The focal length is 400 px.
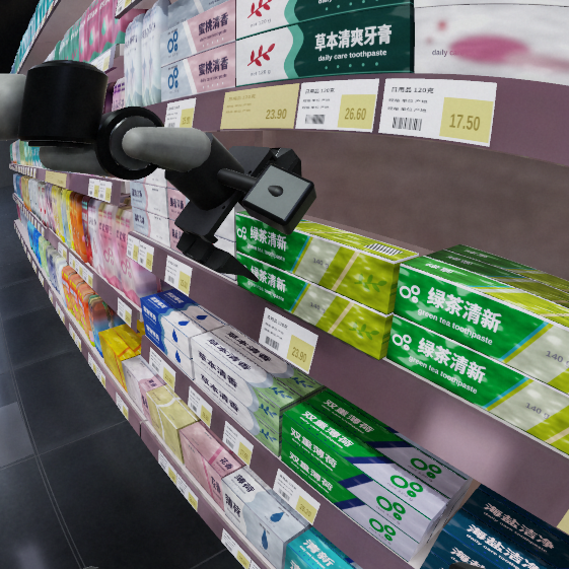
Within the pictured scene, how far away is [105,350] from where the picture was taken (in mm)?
1083

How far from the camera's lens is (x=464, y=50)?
22.5cm

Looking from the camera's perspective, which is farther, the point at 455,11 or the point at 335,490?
the point at 335,490

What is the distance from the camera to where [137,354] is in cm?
100.5

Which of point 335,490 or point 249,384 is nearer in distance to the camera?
point 335,490

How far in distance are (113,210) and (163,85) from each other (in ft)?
1.37

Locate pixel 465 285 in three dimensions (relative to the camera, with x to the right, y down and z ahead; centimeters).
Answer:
(13.3, -0.1, 27.6)

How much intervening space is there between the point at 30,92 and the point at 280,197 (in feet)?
0.65

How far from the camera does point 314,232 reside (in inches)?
15.05

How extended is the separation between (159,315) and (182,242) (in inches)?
15.81

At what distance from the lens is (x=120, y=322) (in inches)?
46.25

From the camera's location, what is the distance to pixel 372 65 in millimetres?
280

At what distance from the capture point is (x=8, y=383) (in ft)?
4.28

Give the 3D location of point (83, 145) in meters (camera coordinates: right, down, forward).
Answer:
(-0.146, -0.105, 0.259)

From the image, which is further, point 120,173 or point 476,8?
point 120,173

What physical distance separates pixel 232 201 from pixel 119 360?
0.80 meters

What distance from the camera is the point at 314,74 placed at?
1.068 feet
